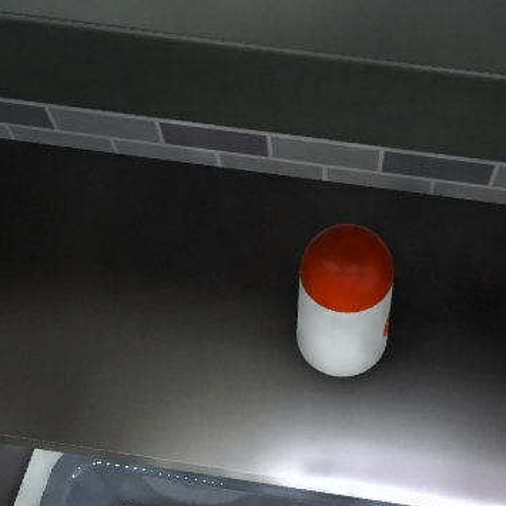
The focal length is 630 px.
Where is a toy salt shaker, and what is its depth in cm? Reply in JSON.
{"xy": [344, 294], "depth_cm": 18.3}
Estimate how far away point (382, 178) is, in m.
0.27
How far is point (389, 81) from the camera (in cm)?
6.4
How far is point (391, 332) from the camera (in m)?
0.24
